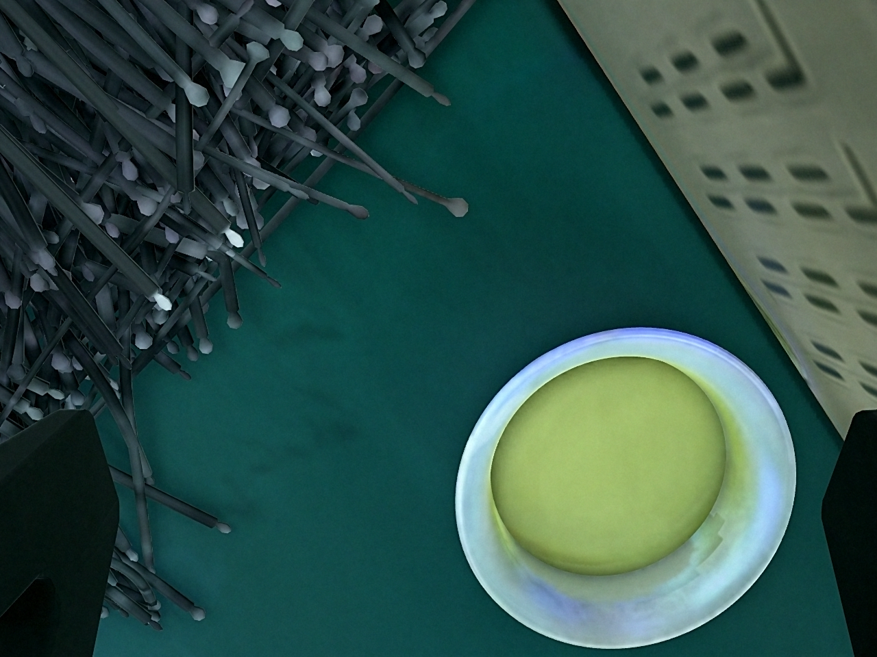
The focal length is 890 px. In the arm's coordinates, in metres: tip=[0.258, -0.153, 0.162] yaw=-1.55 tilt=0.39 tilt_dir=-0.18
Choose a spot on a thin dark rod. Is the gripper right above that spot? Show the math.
Thin dark rod: at (38, 38)
Spot straight below the gripper: (420, 291)
Error right in the image ≈ -0.049 m
Error up in the image ≈ 0.041 m
Image right, in the arm's axes = (cos(yaw), sin(yaw)) = (cos(-1.55), sin(-1.55)) = (0.021, -1.000)
Image up, in the arm's axes = (-sin(yaw), cos(yaw)) = (1.000, 0.021)
Move = error right × image right + error up × image up = -0.049 × (0.021, -1.000) + 0.041 × (1.000, 0.021) = (0.040, 0.050) m
New position = tip + move = (0.258, -0.153) + (0.040, 0.050) = (0.298, -0.103) m
Distance to move = √(0.040² + 0.050²) = 0.064 m
Lined up (within 0.02 m)? 0.064 ≥ 0.02, so no
